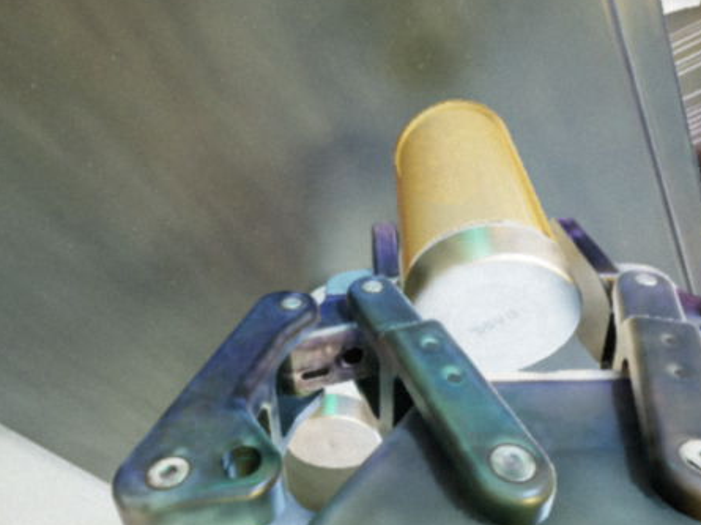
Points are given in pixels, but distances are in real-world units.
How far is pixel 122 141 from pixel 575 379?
227 mm

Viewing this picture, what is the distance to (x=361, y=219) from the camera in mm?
279

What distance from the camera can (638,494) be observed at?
0.074 meters

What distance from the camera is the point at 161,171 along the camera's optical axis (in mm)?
262

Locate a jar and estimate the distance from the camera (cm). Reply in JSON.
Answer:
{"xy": [470, 183], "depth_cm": 15.0}

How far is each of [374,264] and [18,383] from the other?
35.0 cm

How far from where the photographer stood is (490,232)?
0.434ft

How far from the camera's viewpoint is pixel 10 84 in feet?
0.772

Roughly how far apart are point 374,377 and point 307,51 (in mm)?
150

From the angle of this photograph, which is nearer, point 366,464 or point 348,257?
point 366,464

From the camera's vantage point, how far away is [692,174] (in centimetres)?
26.2

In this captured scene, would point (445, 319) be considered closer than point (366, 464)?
No

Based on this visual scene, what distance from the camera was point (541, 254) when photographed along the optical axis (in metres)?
0.128

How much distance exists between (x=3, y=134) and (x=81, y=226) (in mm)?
56

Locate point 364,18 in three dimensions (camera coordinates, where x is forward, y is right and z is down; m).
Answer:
(0.214, 0.006, -0.096)

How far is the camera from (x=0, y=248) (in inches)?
11.70

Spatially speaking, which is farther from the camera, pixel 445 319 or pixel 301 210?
pixel 301 210

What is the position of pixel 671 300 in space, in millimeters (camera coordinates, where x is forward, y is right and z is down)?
(113, 67, 8)
